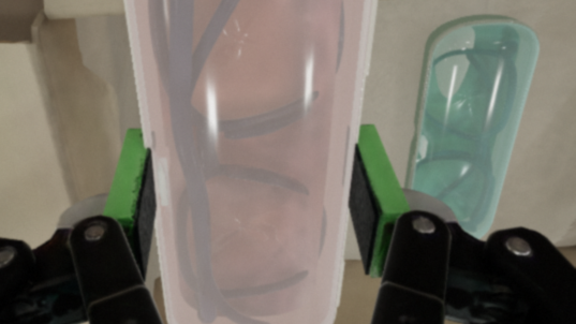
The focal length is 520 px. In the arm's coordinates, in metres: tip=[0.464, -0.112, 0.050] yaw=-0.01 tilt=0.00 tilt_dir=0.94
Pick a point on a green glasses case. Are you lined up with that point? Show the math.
Green glasses case: at (473, 166)
Spot straight below the gripper: (248, 140)
Gap right in the picture ~ 0.138 m
Gap up in the picture ~ -0.101 m
Picture right, in the arm's axes = (cos(yaw), sin(yaw)) = (cos(-0.01), sin(-0.01)) = (1.000, -0.010)
Picture up, in the arm's axes = (-sin(yaw), cos(yaw)) = (0.010, 1.000)
Move = gap right * picture right + gap up * picture up = 0.138 * (1.000, -0.010) + (-0.101) * (0.010, 1.000) = (0.137, -0.102) m
Goal = tip + move = (0.464, -0.112) + (0.137, -0.102) = (0.601, -0.214) m
Length of the move = sqrt(0.137**2 + (-0.102)**2) = 0.171 m
Lined up (within 0.02 m)? 0.171 >= 0.02, so no
